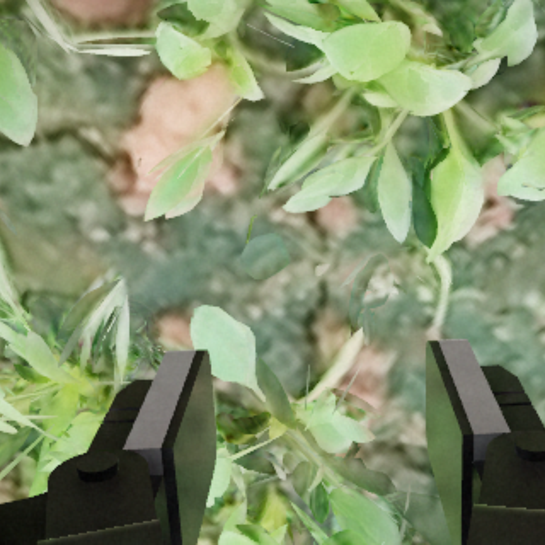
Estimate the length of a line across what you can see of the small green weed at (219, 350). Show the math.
Physical size ≈ 2.0 cm
Edge pixels: (219, 308), (219, 379)
Size in the image = 379 - 308 = 71 px
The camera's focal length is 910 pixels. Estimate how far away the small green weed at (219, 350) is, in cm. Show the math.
Distance from the camera = focal length · physical size / size in the image = 910 · 2.0 / 71 = 25.6 cm
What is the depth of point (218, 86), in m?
0.26
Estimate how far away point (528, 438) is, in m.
0.12
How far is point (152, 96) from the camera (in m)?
0.26
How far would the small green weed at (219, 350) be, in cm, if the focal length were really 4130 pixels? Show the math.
Distance from the camera = focal length · physical size / size in the image = 4130 · 2.0 / 71 = 116.3 cm
